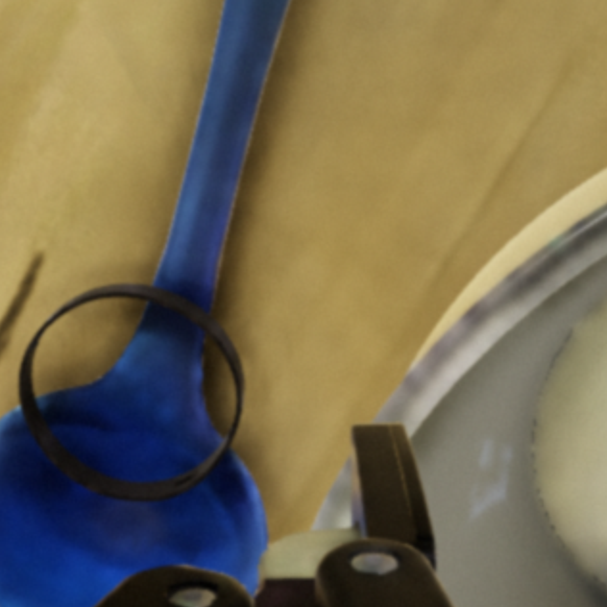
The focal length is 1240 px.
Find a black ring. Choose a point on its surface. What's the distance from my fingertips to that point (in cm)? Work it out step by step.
Where the fingertips would meet: at (507, 483), depth ≈ 17.0 cm
Black ring: at (152, 294), depth ≈ 32.7 cm
Ahead = object depth - fingertip depth = 32.7 - 17.0 = 15.7 cm
Right of the fingertips ≈ -6.4 cm
Down from the fingertips ≈ -3.8 cm
Total distance = sqrt(ahead^2 + right^2 + down^2) = sqrt(15.7^2 + (-6.4)^2 + (-3.8)^2) = 17.4 cm
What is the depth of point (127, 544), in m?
0.366
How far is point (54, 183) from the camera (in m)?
0.339
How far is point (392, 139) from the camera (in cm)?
32.7
